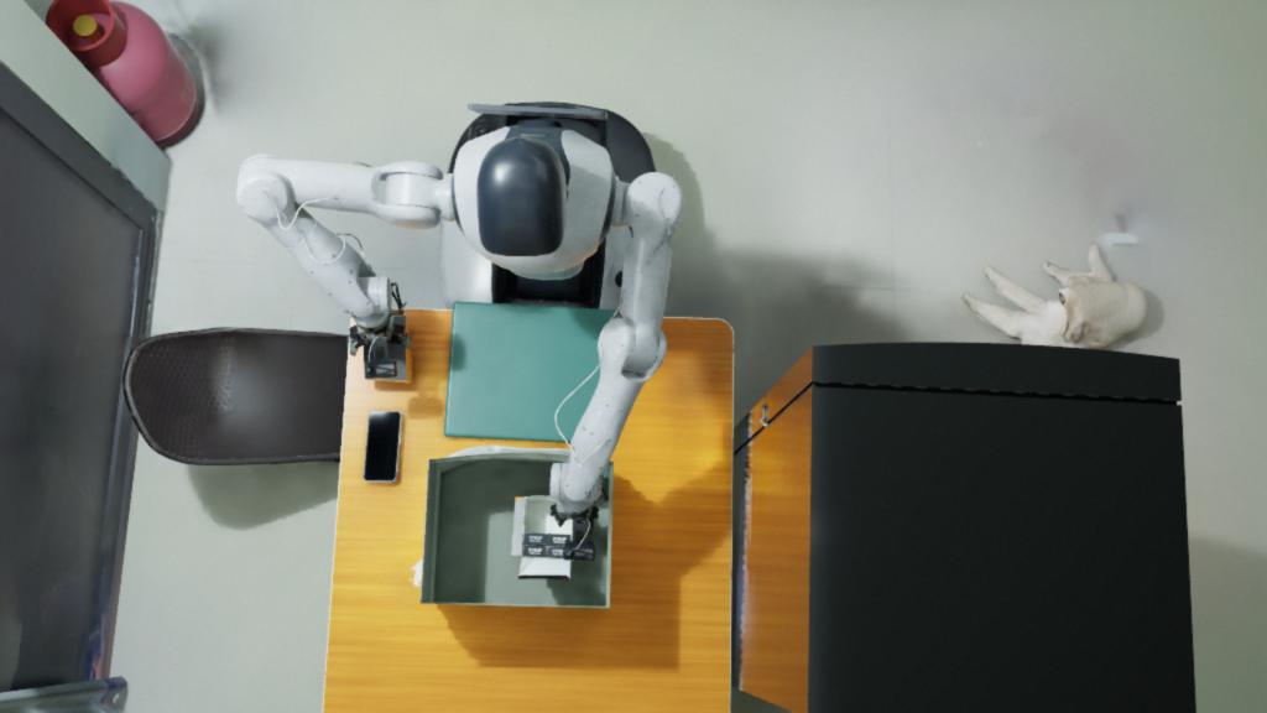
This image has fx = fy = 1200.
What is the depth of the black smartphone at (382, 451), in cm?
282.3
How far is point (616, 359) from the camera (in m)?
2.344
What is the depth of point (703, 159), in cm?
378.7
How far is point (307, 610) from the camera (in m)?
3.457
